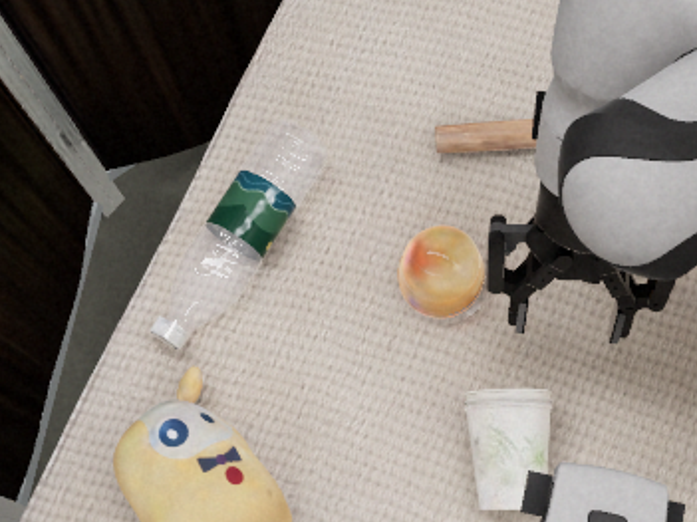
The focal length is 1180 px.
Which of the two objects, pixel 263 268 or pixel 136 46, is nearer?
pixel 263 268

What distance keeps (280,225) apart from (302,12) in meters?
0.24

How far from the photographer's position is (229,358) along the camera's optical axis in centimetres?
104.0

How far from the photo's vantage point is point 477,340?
1.02m

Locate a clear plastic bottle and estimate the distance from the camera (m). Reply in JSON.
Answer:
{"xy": [263, 197], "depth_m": 1.020}

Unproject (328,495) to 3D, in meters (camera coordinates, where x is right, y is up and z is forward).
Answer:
(-0.017, -0.197, 0.993)

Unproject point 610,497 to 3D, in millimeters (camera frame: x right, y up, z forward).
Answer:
(147, -133, 668)

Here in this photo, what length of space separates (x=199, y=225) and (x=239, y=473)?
0.877ft

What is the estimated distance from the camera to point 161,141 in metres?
1.75

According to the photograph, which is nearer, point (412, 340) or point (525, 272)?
point (525, 272)

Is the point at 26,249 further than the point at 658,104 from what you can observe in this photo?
Yes

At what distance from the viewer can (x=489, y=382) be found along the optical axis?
1.01m

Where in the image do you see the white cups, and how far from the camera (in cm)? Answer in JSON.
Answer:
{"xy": [497, 441], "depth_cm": 93.3}

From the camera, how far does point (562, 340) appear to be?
101.8cm

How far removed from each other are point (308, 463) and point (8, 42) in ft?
2.21

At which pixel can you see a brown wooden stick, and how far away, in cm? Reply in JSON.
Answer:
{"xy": [459, 141], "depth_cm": 106.1}

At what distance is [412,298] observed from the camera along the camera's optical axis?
3.365ft

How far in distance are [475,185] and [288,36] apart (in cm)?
23.6

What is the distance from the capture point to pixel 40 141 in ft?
5.18

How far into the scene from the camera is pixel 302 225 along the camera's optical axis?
107.5cm
